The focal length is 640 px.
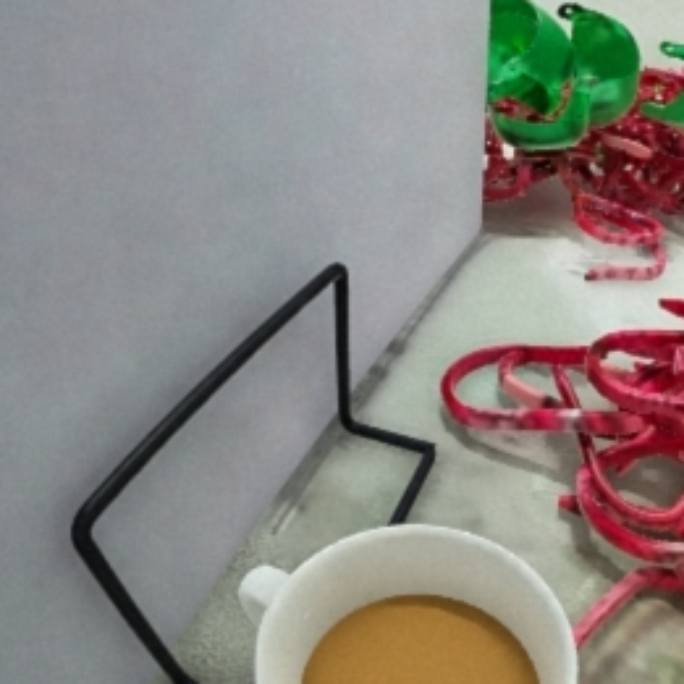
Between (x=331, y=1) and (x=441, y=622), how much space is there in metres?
0.231

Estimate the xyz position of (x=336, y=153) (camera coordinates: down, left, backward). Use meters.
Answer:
(-0.082, 0.004, -0.272)

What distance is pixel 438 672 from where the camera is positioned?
0.147 metres

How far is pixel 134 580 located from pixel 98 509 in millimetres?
46

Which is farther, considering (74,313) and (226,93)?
(226,93)

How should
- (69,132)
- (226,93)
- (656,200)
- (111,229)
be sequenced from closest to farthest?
1. (69,132)
2. (111,229)
3. (226,93)
4. (656,200)

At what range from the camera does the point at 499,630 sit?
0.505 ft

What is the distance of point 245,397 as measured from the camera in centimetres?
24.5

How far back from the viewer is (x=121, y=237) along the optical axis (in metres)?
0.174

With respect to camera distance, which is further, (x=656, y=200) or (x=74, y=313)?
(x=656, y=200)

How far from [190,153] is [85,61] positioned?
5.0cm

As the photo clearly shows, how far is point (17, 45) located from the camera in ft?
0.421

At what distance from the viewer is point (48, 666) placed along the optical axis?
161 mm

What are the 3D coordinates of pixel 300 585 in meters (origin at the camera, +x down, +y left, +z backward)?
(0.060, 0.012, -0.151)

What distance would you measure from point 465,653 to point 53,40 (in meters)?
0.187

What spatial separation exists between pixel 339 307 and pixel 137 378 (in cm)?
9.7

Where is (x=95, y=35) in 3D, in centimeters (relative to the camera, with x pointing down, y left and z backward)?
(-8.1, 6.5, -14.8)

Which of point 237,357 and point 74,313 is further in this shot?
point 237,357

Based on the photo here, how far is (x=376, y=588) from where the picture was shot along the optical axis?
16.7 cm

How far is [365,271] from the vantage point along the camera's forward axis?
1.054 ft

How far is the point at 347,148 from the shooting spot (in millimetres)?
279

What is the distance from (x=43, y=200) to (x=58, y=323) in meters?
0.032

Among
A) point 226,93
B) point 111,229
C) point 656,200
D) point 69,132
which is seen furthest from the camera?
point 656,200
